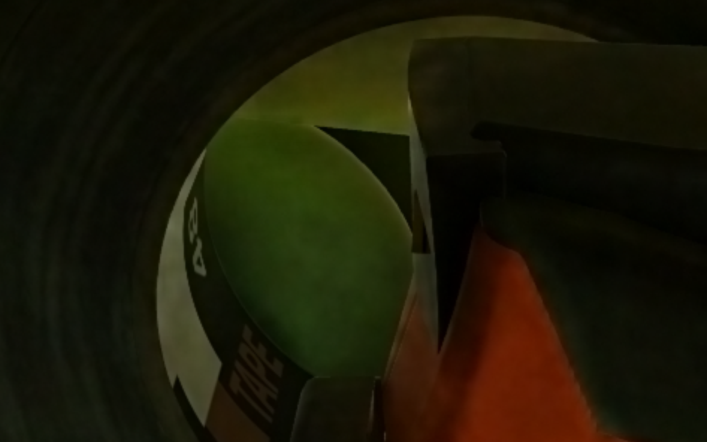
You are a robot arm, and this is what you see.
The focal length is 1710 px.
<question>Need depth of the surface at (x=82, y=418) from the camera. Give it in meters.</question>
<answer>Roughly 0.217 meters.</answer>
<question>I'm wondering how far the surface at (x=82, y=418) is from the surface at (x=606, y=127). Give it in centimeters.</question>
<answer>Roughly 10.4 centimeters.</answer>
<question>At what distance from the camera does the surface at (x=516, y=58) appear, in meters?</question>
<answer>Roughly 0.150 meters.</answer>
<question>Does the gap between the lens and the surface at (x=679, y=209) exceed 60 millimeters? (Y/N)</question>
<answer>Y.</answer>
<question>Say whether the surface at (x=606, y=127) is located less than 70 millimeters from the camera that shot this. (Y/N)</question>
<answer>N.</answer>
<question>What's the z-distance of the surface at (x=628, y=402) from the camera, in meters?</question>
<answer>Roughly 0.128 meters.</answer>
